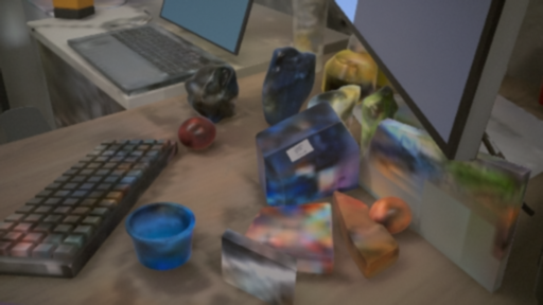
The straight-line distance between the blue cup at (158, 244) and the orange-brown wedge at (375, 245) is 0.222 m.
In reality, the blue cup is 0.063 m wide.
